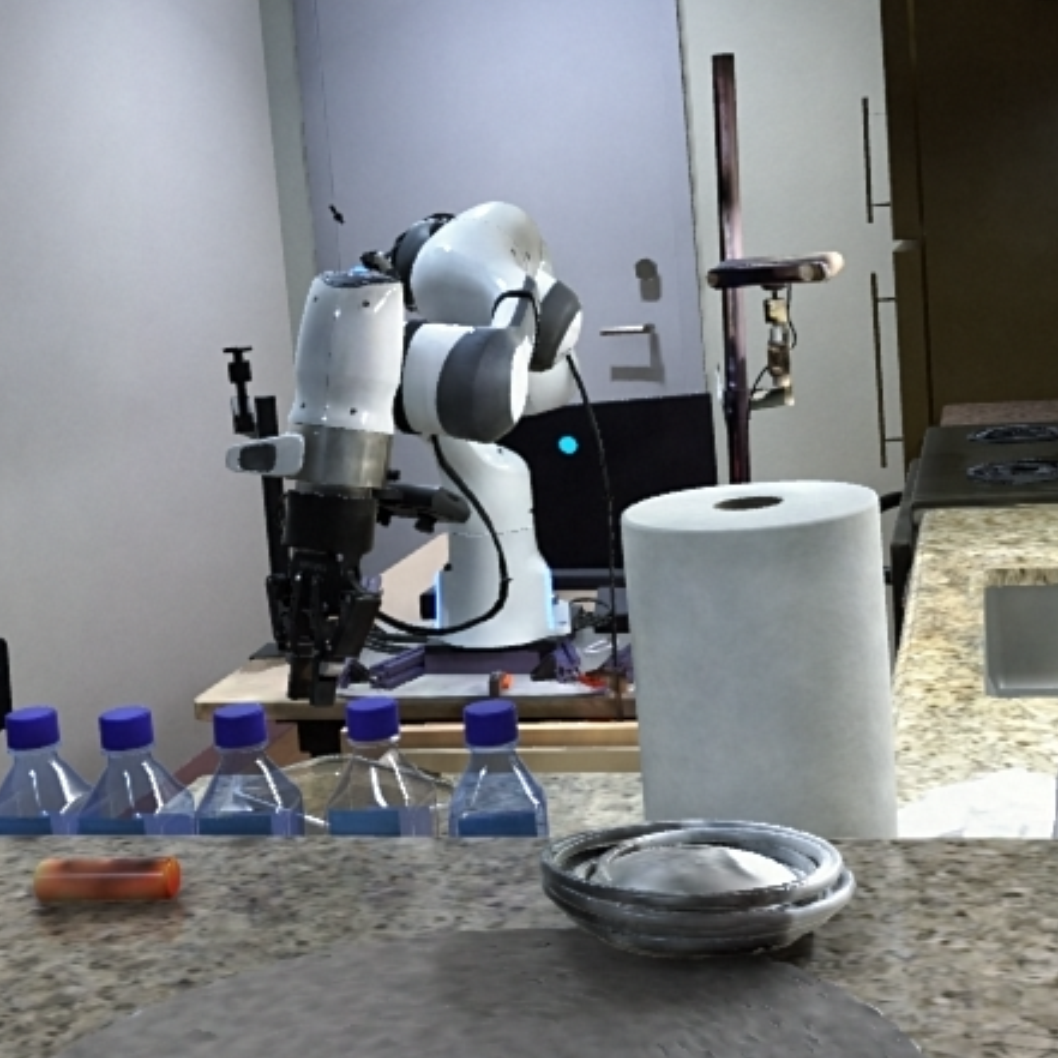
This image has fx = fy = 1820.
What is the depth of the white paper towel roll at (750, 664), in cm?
102.0
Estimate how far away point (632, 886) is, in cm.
83.0
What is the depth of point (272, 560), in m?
2.50
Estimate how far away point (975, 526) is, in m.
2.38
